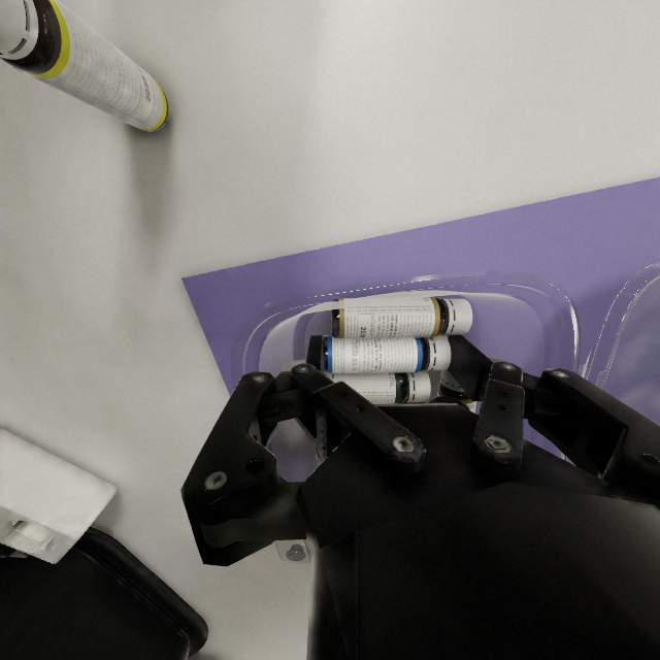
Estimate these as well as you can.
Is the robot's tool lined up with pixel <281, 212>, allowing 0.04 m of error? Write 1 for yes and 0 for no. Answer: 0
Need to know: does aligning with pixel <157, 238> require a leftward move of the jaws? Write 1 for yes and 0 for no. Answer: 1
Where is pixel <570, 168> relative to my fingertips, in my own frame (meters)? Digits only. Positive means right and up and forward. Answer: (0.097, 0.101, 0.009)
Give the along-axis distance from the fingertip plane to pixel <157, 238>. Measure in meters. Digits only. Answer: 0.010
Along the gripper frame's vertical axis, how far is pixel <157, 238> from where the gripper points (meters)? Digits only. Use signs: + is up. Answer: 0.065
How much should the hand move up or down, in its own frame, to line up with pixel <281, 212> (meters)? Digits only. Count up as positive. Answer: 0.079
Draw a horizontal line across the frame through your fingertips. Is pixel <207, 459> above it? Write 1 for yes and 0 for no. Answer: 0
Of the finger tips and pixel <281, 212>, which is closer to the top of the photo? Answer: pixel <281, 212>
